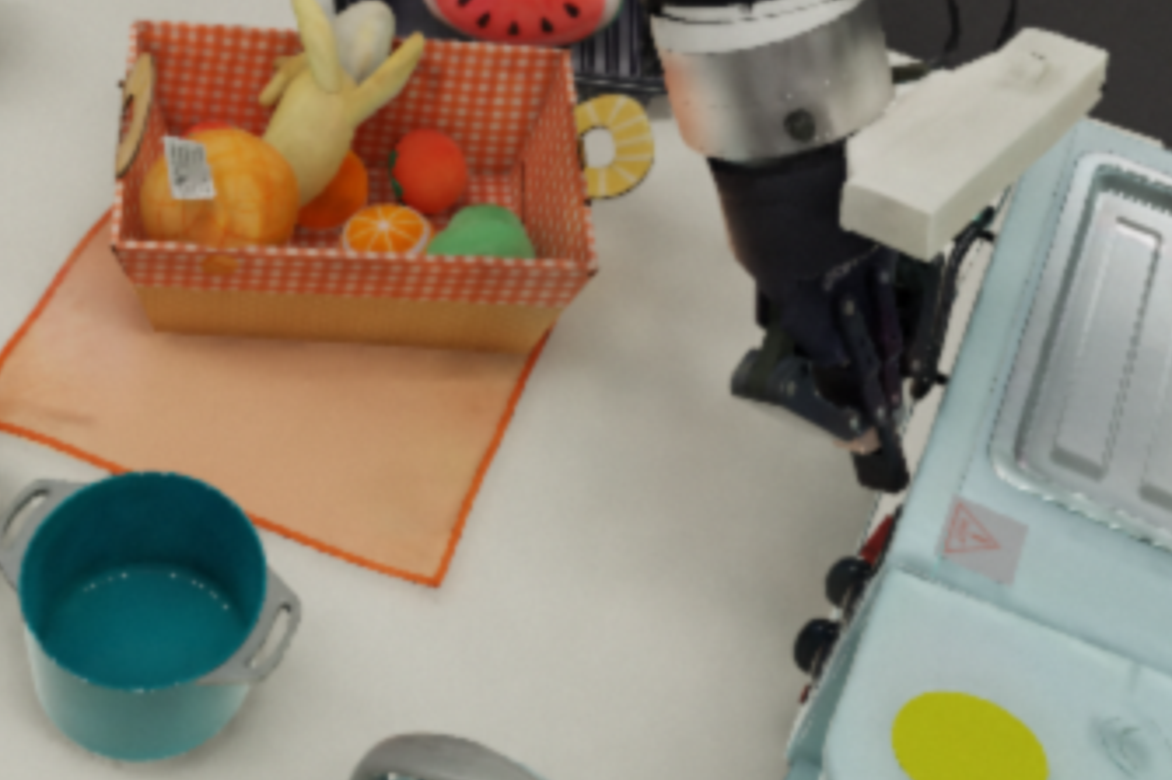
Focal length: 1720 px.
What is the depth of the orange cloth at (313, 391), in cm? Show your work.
Real span ≈ 27.7 cm
Edges: (46, 291), (492, 458)
Span in pixels = √((492 − 46)² + (458 − 291)²) = 476 px
Distance = focal length × real span / span in pixels = 1720 × 27.7 / 476 = 100.1 cm
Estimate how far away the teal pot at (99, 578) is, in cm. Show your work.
Real span ≈ 13.1 cm
Edges: (111, 476), (200, 744)
Span in pixels = √((200 − 111)² + (744 − 476)²) = 282 px
Distance = focal length × real span / span in pixels = 1720 × 13.1 / 282 = 79.9 cm
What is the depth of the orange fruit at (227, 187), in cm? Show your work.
Real span ≈ 8.4 cm
Edges: (140, 187), (296, 187)
Span in pixels = 296 − 140 = 156 px
Distance = focal length × real span / span in pixels = 1720 × 8.4 / 156 = 92.6 cm
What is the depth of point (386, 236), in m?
0.995
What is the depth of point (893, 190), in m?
0.608
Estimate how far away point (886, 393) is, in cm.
73.6
